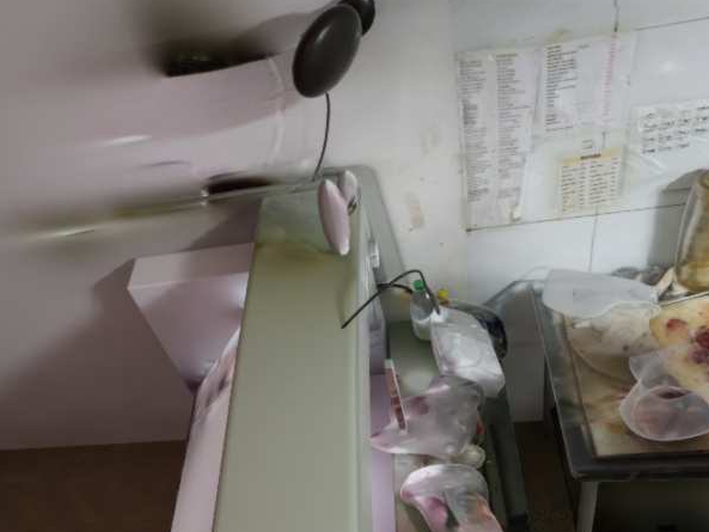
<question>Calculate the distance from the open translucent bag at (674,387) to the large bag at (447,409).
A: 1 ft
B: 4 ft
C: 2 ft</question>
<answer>C</answer>
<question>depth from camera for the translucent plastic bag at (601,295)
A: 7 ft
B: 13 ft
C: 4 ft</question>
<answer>A</answer>
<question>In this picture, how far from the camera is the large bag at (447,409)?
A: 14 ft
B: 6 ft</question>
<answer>B</answer>
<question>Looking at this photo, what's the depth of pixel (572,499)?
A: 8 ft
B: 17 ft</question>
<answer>A</answer>
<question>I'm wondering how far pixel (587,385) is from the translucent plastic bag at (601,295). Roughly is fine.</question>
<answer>1 ft</answer>
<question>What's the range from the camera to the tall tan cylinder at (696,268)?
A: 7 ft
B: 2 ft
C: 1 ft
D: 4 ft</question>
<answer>A</answer>
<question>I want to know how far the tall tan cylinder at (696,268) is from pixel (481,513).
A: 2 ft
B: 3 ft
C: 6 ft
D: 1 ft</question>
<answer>B</answer>
